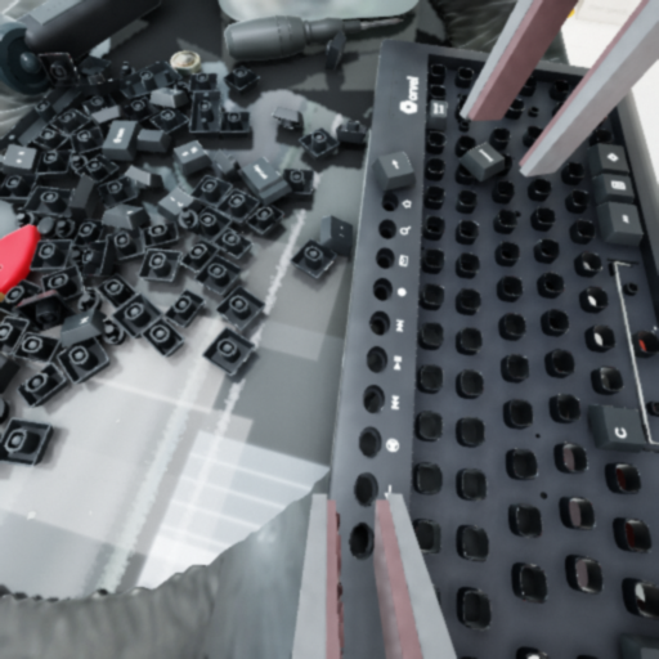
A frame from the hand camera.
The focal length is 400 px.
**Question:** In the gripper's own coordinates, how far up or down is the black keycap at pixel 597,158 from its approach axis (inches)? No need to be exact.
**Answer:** 4 in up

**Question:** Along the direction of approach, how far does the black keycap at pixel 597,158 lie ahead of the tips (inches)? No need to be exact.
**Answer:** About 6 in

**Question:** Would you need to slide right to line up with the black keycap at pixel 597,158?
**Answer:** Yep

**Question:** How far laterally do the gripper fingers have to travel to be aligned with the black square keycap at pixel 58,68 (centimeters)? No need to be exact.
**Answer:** 17 cm to the left

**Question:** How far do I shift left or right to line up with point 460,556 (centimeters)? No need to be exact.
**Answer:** 4 cm to the right

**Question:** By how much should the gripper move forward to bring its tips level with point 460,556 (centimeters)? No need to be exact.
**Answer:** About 3 cm

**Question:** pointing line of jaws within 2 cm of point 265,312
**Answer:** Nope

